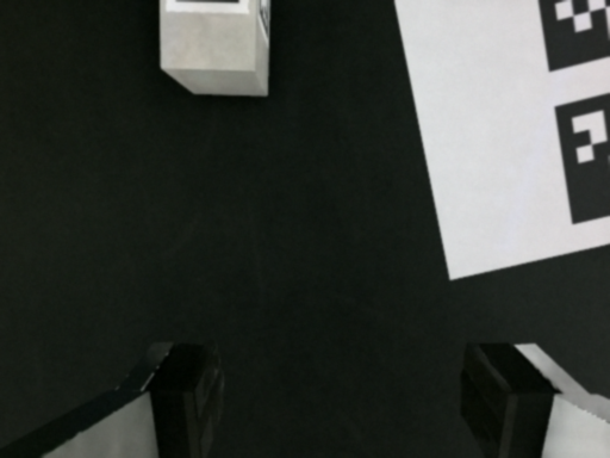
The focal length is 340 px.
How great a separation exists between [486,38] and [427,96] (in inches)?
1.19

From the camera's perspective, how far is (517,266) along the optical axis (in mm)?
142

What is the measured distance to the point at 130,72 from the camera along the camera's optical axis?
13.6cm

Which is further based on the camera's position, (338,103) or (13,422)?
(13,422)

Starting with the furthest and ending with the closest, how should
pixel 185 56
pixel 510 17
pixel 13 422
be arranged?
1. pixel 13 422
2. pixel 510 17
3. pixel 185 56

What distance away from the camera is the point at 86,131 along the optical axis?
0.457 feet

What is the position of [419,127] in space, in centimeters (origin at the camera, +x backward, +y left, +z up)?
(-13.6, -4.6, 4.1)

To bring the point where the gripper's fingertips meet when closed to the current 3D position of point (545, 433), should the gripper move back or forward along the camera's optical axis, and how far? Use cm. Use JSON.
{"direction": "back", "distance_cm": 1.8}

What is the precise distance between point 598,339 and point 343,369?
109mm

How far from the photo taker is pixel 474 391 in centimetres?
7.1

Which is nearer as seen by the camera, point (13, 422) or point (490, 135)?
point (490, 135)

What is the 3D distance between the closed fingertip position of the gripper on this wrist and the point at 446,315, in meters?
0.08

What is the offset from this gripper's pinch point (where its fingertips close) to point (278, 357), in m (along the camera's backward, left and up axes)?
(-0.070, 0.020, -0.023)

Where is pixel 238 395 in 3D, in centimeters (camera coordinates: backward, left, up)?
(-15.2, 3.0, -7.4)

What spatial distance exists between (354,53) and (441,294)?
4.10 inches

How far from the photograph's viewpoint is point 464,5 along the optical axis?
13.0 centimetres

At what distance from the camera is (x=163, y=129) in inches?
5.46

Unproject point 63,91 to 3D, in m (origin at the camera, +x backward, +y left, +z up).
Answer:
(-0.138, 0.097, 0.056)

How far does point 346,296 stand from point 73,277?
0.12m

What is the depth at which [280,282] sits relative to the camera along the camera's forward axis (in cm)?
14.5

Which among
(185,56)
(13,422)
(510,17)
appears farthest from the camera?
(13,422)

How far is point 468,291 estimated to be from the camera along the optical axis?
0.472ft

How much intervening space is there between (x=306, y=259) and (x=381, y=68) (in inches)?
3.22

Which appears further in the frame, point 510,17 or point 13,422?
point 13,422

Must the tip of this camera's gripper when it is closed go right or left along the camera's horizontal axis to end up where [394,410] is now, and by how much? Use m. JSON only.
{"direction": "right", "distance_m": 0.032}

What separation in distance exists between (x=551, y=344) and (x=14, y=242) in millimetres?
234

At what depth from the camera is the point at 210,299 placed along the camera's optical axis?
14.7 cm
